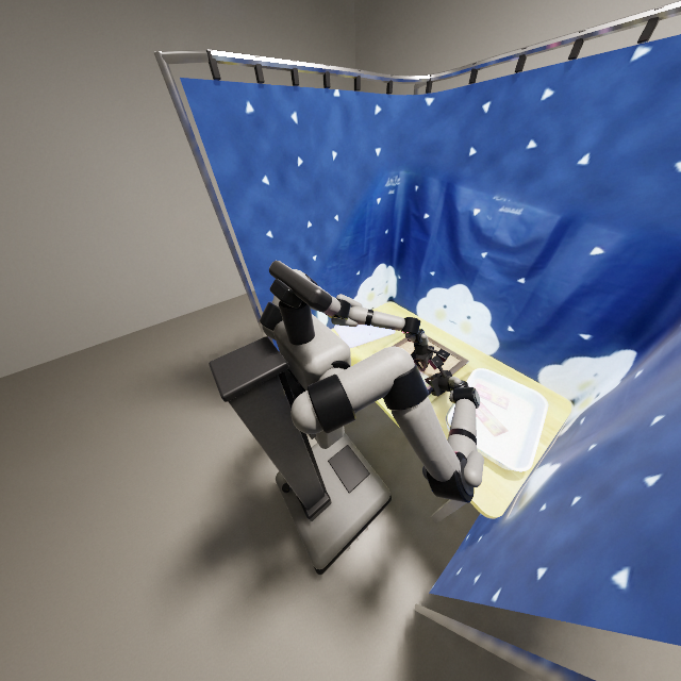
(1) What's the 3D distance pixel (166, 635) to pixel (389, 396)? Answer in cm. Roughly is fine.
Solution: 154 cm
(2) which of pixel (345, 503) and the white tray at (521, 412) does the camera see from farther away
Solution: pixel (345, 503)
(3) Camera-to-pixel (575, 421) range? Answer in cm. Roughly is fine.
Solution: 71 cm
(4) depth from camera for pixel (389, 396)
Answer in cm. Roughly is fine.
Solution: 40 cm
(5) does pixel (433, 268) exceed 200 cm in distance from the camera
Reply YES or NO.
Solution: NO
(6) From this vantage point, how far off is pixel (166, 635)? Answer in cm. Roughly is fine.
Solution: 92 cm
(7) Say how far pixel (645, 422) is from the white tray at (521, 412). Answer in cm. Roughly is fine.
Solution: 48 cm
